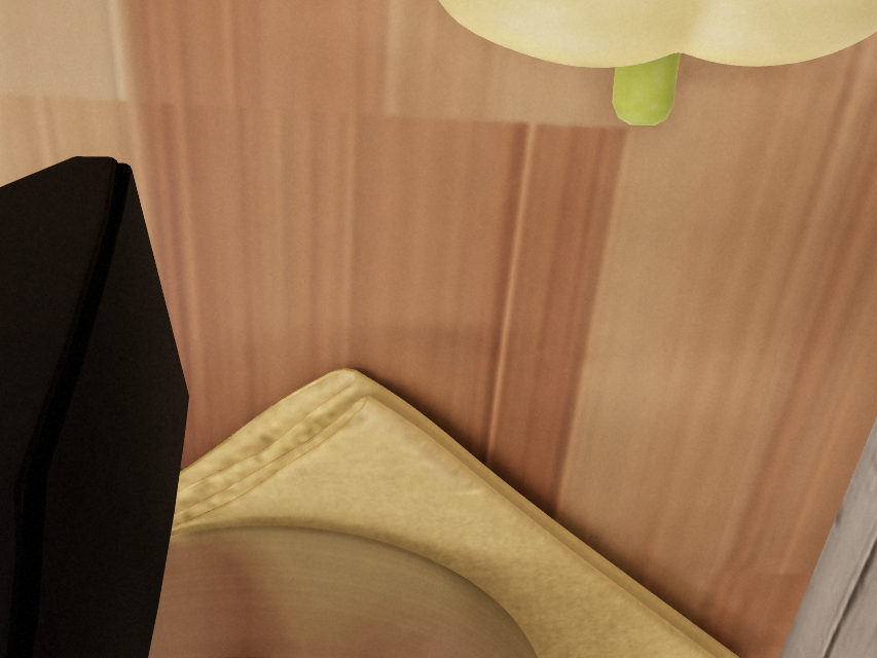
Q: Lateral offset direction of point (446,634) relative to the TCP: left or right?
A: From what I can see, left.
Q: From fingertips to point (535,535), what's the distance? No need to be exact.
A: approx 11 cm
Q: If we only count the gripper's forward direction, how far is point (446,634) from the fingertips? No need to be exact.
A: I'd say 4 cm.
